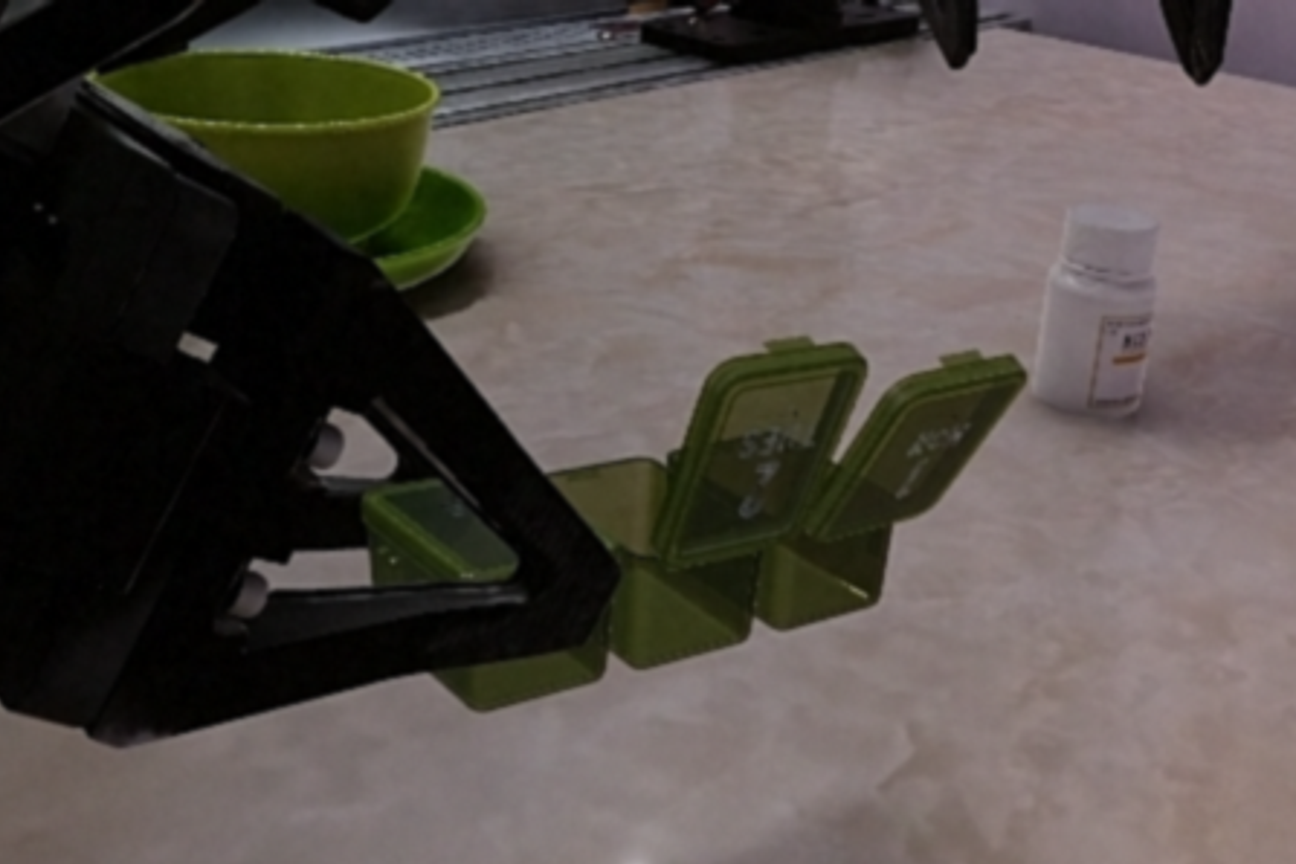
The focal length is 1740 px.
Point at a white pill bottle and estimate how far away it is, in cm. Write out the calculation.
Pixel: (1103, 346)
Edges: (1083, 417), (1105, 270)
Apparent size = √((1105 − 1083)² + (417 − 270)²) = 149 px
Actual size ≈ 4.5 cm
Distance from the camera = focal length × actual size / apparent size = 1740 × 4.5 / 149 = 52.6 cm
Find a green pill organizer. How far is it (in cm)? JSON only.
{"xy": [700, 581], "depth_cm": 29.0}
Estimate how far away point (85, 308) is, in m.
0.183
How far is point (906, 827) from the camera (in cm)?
33.6
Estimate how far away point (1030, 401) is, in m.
0.545
